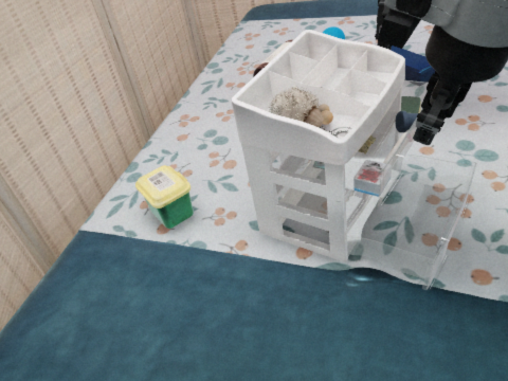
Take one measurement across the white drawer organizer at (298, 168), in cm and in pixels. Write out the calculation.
Physical size ≈ 30.8 cm
Edge pixels: (314, 251), (383, 47)
Apparent size = √((383 - 314)² + (251 - 47)²) = 215 px
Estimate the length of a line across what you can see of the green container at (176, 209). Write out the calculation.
Physical size ≈ 6.8 cm
Edge pixels: (153, 213), (192, 208)
Apparent size = √((192 - 153)² + (213 - 208)²) = 39 px
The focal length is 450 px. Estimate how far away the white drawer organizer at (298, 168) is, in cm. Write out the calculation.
Depth = focal length · physical size / apparent size = 450 · 30.8 / 215 = 64.5 cm
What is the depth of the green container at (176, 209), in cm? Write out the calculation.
Depth = focal length · physical size / apparent size = 450 · 6.8 / 39 = 78.5 cm
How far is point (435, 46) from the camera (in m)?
0.439
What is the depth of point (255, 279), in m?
0.665
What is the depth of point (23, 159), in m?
1.007
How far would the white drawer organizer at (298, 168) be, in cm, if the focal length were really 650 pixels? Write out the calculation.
Depth = focal length · physical size / apparent size = 650 · 30.8 / 215 = 93.1 cm
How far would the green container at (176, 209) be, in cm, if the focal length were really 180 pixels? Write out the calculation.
Depth = focal length · physical size / apparent size = 180 · 6.8 / 39 = 31.4 cm
